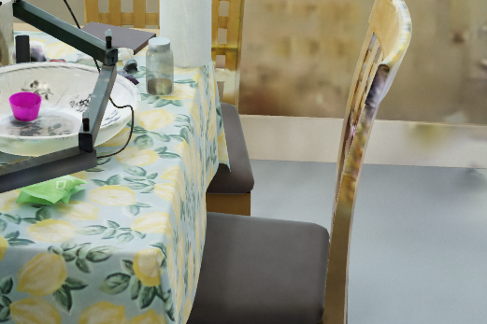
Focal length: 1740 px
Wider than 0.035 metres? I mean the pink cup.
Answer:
Yes.
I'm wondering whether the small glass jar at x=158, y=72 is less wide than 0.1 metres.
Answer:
Yes.
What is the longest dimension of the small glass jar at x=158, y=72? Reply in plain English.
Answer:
Lengthwise, the small glass jar at x=158, y=72 comes in at around 0.08 metres.
